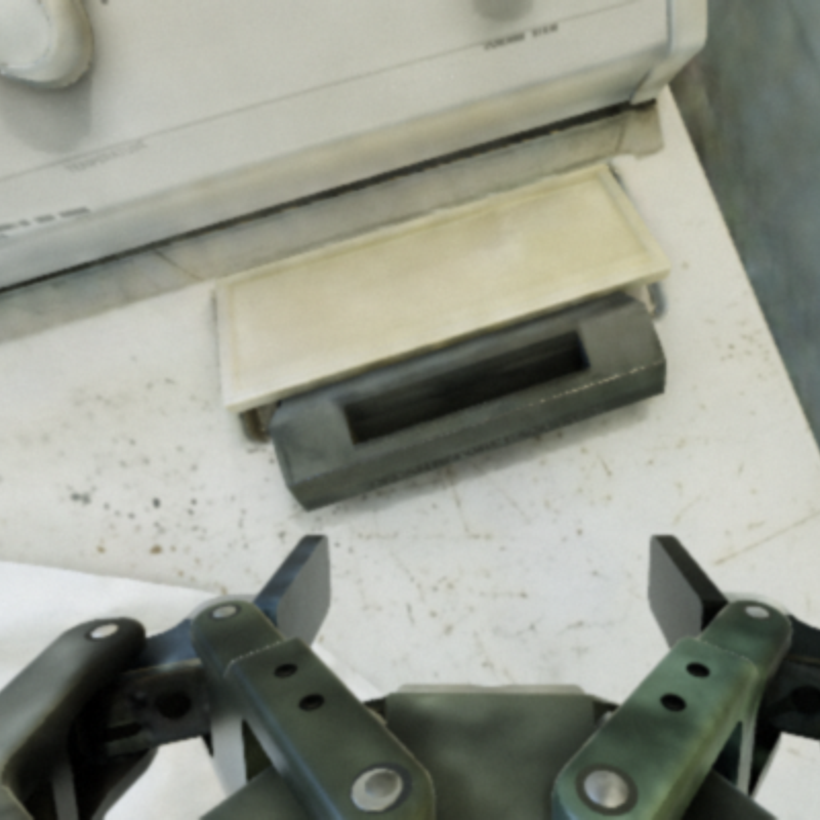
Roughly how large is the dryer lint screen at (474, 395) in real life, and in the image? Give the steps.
Physical size ≈ 17.8 cm
Endpoints: (279, 461), (657, 334)
Apparent size = √((657 - 279)² + (461 - 334)²) = 399 px
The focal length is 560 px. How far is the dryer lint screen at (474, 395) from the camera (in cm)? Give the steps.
Depth = focal length × physical size / apparent size = 560 × 17.8 / 399 = 25.0 cm
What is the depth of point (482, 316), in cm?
26.2
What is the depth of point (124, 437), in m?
0.284
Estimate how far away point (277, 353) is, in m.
0.267
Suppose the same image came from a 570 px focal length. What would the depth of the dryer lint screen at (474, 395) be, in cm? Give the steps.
Depth = focal length × physical size / apparent size = 570 × 17.8 / 399 = 25.4 cm
